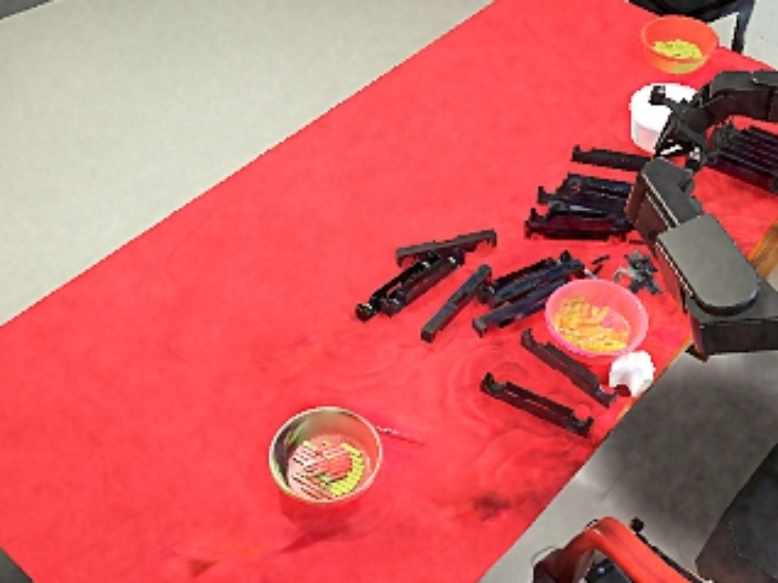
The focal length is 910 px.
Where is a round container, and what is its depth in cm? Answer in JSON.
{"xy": [355, 437], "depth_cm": 144.5}
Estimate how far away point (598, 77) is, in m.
2.03
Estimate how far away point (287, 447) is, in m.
1.42
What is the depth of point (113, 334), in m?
1.58
